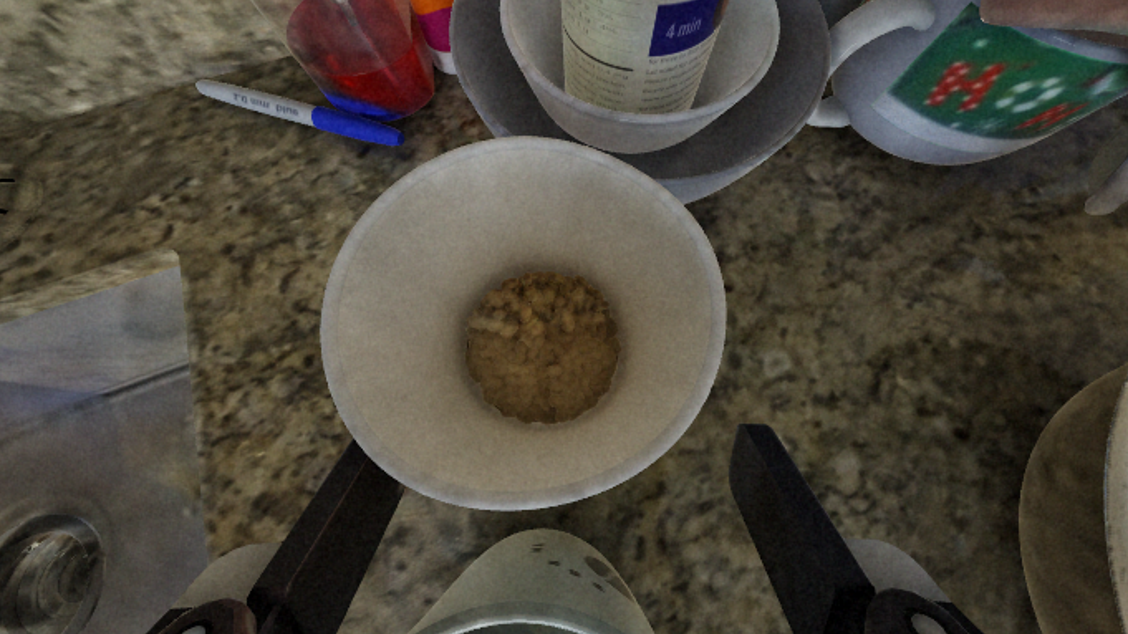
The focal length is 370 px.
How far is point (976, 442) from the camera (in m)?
0.18
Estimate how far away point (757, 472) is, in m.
0.08
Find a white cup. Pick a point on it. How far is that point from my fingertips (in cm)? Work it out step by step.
Where the fingertips would meet: pixel (568, 421), depth ~ 10.8 cm
White cup: pixel (414, 381), depth ~ 10.9 cm
Forward = object depth - fingertip depth = 10.9 - 10.8 = 0.1 cm
Right of the fingertips ~ -4.5 cm
Down from the fingertips ~ -1.0 cm
Distance = sqrt(forward**2 + right**2 + down**2) = sqrt(0.1**2 + (-4.5)**2 + (-1.0)**2) = 4.6 cm
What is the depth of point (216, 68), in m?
0.23
